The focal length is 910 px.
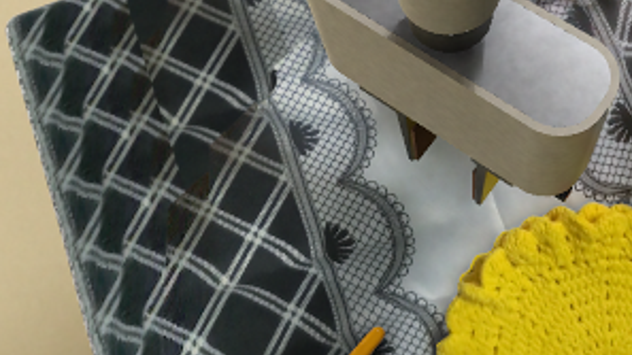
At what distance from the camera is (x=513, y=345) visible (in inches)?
29.71

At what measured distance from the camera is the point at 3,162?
1.70 m

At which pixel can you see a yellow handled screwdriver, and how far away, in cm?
[371,345], 77.0 cm

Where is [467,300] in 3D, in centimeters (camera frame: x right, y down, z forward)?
(12.8, 10.4, 76.4)

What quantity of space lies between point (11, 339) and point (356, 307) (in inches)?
40.21

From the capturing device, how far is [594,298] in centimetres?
75.4

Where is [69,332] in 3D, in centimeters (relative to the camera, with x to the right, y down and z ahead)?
(-42.4, 26.8, 161.5)

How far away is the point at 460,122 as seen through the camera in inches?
16.15

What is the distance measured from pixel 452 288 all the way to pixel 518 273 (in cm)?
5.8

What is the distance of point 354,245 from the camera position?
0.80m

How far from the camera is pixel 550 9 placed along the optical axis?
81.8cm

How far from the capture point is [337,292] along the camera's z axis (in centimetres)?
79.6

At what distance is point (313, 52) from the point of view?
0.84 metres
